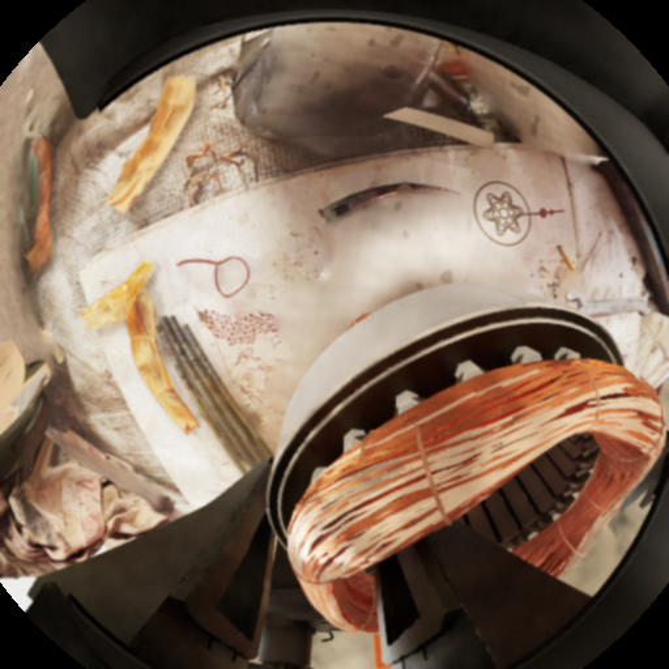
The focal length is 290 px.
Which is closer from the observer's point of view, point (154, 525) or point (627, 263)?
point (627, 263)

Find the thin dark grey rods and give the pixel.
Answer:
(188, 367)

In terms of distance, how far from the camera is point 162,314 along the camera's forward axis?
0.14 m

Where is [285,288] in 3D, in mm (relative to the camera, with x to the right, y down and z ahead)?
(-23, -22, 135)

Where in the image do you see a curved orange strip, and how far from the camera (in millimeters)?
(139, 340), 141 millimeters

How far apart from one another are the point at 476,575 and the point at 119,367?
203 millimetres

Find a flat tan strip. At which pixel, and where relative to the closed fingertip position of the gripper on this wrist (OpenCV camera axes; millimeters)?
[457,127], offset (70, -160, 28)

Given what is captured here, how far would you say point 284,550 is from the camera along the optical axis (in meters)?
0.33

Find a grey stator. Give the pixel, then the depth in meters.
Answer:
[472,374], 0.050 meters

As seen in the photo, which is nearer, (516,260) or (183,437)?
(516,260)

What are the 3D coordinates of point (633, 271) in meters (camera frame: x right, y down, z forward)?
(0.219, -0.046, 0.124)

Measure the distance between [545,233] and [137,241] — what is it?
22.5 centimetres

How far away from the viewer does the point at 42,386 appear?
0.12 metres

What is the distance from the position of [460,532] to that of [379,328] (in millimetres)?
49

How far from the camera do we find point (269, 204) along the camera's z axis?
12.2 cm

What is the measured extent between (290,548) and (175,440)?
0.512 feet

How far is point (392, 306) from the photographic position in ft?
0.25

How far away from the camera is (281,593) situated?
9.59 inches

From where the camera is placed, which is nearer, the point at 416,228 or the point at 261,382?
the point at 416,228

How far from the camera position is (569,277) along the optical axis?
129 millimetres

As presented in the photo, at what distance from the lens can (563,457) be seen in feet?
0.24
